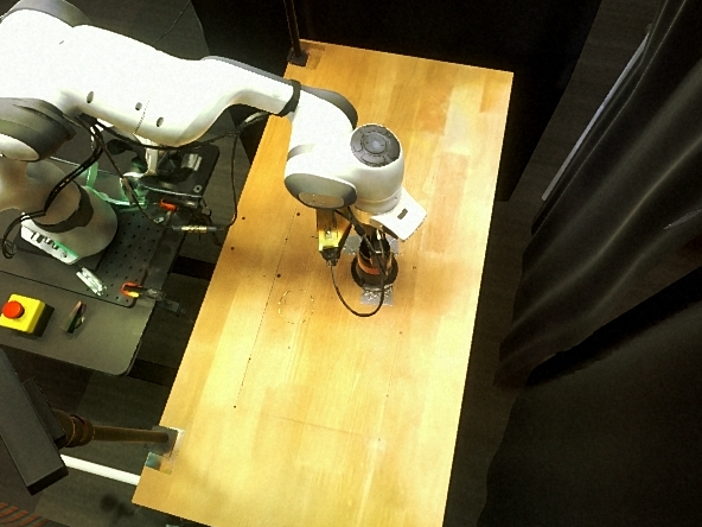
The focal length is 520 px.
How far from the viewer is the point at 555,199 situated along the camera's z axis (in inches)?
72.19

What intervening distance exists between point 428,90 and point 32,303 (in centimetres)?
107.2

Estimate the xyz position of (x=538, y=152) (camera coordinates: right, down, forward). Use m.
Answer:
(0.812, -0.480, 2.259)

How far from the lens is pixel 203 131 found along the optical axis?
68.3 cm

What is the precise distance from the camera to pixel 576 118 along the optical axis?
7.591ft

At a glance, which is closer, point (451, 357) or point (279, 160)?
point (451, 357)

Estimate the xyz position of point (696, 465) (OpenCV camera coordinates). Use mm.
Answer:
(443, 259, 681)

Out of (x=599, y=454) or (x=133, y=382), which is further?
(x=133, y=382)

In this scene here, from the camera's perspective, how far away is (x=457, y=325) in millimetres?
1126

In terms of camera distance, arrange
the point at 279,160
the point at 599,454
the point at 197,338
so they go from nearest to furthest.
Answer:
the point at 599,454
the point at 197,338
the point at 279,160

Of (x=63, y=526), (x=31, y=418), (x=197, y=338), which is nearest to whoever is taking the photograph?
(x=31, y=418)

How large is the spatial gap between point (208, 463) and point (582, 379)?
86.3 centimetres

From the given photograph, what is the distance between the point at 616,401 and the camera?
38.99 inches

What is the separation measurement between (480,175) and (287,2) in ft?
2.029

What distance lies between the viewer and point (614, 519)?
858 millimetres

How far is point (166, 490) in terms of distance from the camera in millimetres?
1031

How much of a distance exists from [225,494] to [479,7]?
123.0 centimetres

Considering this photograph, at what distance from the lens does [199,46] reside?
2555 mm

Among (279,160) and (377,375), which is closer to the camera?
(377,375)

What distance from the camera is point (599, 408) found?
1062 mm

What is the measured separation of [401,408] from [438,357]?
0.131 metres

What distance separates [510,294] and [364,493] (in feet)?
4.013

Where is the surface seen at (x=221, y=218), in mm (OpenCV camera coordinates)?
(-553, -190, 2207)
